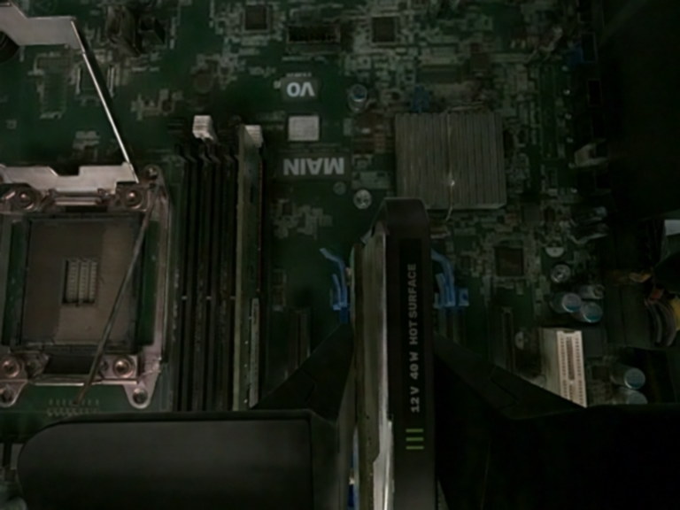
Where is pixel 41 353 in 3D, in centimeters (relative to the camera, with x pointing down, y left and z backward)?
(4.1, 12.4, -15.1)

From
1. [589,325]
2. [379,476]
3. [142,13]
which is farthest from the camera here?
[142,13]

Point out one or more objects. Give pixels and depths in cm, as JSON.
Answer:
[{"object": "memory stick", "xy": [242, 403], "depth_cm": 12.2}, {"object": "gpu", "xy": [408, 441], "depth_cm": 7.3}]

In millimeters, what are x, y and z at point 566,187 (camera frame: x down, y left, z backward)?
(-29, -97, -156)

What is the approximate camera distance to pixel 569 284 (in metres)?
0.15

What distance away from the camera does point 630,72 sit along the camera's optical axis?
12.0 cm

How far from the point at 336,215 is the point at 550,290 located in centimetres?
9.4

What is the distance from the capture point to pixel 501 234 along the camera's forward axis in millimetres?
154

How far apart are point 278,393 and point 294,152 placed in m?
0.12

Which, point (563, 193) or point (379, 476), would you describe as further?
point (563, 193)

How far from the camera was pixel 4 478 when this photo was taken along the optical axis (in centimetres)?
14.9

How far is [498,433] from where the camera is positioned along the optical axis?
5.6 centimetres

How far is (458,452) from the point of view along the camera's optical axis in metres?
0.07

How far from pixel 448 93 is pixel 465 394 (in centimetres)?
13.9

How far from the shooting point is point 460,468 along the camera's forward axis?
0.229 ft

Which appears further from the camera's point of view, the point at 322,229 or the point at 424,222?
the point at 322,229

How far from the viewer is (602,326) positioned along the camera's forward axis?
148mm

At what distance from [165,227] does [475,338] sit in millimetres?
139
